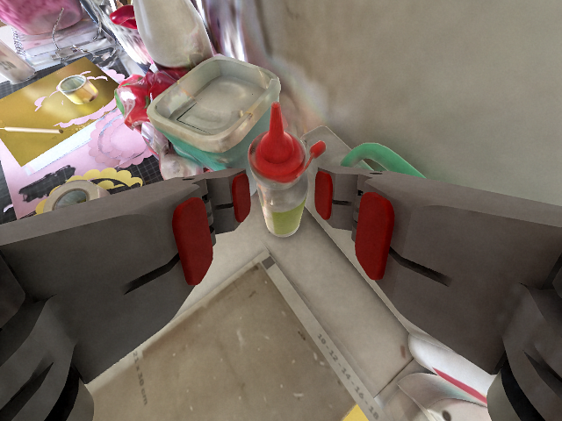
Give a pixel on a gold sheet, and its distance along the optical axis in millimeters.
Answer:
(18, 142), 312 millimeters

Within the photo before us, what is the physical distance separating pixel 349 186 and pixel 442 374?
8.09 inches

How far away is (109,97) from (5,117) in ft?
0.603

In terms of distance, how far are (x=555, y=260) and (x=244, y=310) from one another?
8.79 inches

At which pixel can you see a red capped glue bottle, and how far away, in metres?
[286, 220], 0.189 metres

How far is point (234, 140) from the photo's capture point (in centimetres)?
14.7

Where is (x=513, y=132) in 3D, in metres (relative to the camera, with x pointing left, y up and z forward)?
(-0.110, 0.037, 0.085)

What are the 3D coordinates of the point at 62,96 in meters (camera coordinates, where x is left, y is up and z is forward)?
(0.434, 0.228, 0.357)

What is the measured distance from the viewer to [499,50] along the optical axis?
7.6cm

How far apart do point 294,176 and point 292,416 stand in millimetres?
215

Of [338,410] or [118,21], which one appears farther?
[118,21]

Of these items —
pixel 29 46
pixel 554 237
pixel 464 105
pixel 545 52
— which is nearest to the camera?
pixel 554 237

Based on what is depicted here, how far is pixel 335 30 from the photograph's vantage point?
0.127 metres

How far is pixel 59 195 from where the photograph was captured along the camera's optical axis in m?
0.249

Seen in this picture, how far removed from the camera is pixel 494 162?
0.096 m

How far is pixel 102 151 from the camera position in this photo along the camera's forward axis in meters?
0.307

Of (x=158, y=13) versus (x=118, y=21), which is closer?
(x=158, y=13)

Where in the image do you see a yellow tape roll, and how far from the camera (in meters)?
(83, 89), 0.331 meters

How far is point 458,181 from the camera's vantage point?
0.115 m

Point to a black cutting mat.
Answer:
[47, 182]

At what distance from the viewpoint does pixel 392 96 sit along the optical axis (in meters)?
0.120

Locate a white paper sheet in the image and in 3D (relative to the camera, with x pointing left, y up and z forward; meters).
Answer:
[39, 161], at (0.401, 0.081, 0.298)

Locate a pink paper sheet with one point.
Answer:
(84,163)
